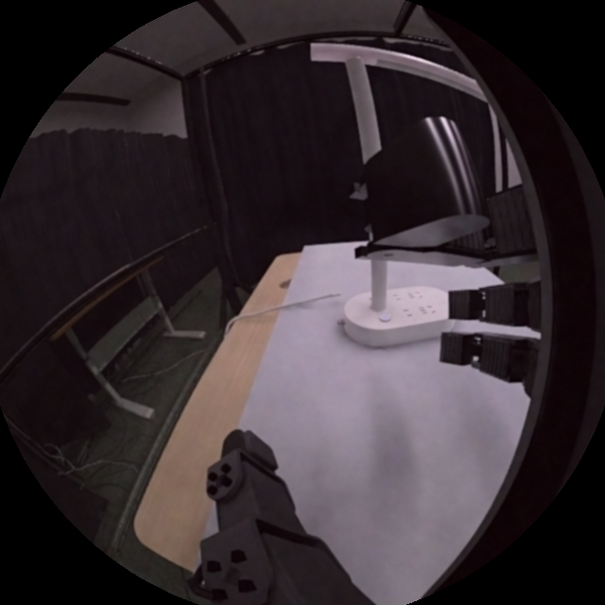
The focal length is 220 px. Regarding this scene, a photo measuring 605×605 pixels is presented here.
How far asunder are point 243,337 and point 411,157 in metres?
0.368

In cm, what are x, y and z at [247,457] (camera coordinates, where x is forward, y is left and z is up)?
(7.2, 2.2, -6.2)

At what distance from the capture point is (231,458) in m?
0.066

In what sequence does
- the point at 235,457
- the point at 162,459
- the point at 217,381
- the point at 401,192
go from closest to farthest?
the point at 401,192, the point at 235,457, the point at 162,459, the point at 217,381

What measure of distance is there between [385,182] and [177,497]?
286 mm

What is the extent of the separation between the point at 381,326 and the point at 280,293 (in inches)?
11.06

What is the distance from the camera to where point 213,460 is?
0.588ft

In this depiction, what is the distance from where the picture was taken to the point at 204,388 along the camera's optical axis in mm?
273

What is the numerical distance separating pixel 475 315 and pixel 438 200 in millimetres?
141

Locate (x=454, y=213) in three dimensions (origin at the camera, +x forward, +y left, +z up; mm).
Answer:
(29, -25, 15)

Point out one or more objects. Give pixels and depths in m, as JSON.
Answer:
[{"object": "white desk lamp", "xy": [419, 310], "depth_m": 0.274}]

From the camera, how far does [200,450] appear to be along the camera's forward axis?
0.190 m

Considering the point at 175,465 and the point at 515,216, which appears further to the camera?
the point at 175,465

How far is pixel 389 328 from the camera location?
0.835 ft

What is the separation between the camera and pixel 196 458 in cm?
18.1

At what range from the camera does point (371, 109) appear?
0.536ft

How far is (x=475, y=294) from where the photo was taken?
0.125 metres

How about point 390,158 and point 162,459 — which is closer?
point 390,158
